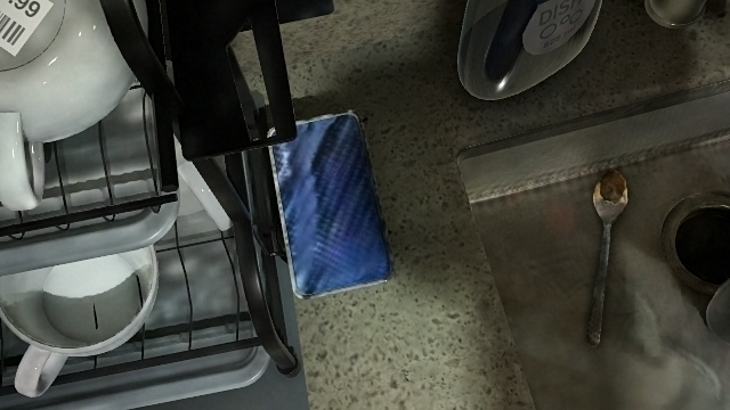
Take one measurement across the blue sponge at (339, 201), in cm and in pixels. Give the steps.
True span ≈ 7.2 cm
Endpoints: (284, 213), (374, 194)
Span in pixels = √((374 − 284)² + (213 − 194)²) = 92 px
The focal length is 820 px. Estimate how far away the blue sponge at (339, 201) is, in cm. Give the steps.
Depth = focal length × true span / span in pixels = 820 × 7.2 / 92 = 64.2 cm
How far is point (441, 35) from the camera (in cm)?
77.4
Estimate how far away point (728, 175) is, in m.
0.87
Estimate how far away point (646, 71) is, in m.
0.74
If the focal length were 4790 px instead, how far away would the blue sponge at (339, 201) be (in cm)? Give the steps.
Depth = focal length × true span / span in pixels = 4790 × 7.2 / 92 = 374.9 cm
